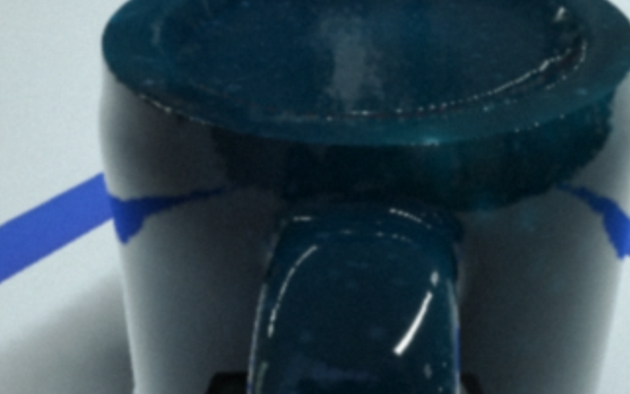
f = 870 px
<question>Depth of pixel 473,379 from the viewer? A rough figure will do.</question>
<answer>12 centimetres.</answer>
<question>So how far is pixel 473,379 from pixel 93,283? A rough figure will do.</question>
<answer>15 centimetres.</answer>
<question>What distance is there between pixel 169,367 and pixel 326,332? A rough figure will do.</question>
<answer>6 centimetres.</answer>
